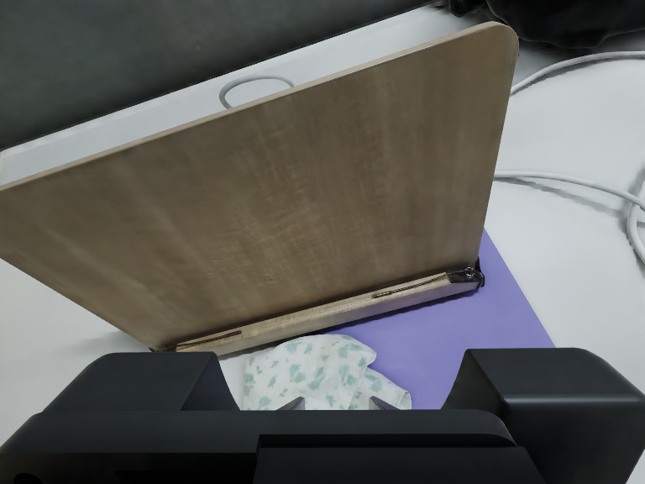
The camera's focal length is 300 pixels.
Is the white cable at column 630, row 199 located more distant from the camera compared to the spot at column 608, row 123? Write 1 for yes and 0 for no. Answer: 0
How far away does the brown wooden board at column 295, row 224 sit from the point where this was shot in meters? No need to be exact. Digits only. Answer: 0.26
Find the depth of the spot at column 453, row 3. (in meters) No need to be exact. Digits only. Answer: 0.51
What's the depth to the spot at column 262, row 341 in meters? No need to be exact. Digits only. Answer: 0.36
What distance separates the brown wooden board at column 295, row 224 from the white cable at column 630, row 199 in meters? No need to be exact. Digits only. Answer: 0.38
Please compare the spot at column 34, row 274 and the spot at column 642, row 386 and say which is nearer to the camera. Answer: spot at column 34, row 274
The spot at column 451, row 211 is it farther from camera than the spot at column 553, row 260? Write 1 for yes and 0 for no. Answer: 0
